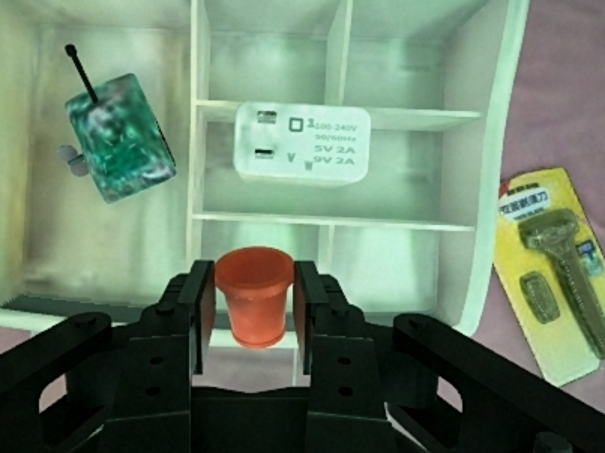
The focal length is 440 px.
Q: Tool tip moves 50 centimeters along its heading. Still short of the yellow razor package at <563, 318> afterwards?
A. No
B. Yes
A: A
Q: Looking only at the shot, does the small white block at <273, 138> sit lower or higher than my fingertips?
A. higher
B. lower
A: A
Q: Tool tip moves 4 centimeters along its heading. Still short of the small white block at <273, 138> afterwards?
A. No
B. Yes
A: A
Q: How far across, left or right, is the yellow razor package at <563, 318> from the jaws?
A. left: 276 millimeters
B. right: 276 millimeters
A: B
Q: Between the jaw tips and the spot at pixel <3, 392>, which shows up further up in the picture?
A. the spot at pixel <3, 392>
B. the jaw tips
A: B
